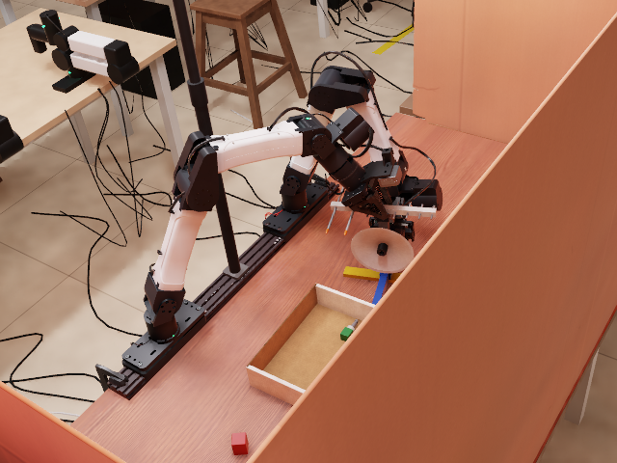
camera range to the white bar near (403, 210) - 1.6 m
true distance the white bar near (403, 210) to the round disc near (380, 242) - 0.1 m
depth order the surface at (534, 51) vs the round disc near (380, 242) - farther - the surface at (534, 51)
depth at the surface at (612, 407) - 2.3 m
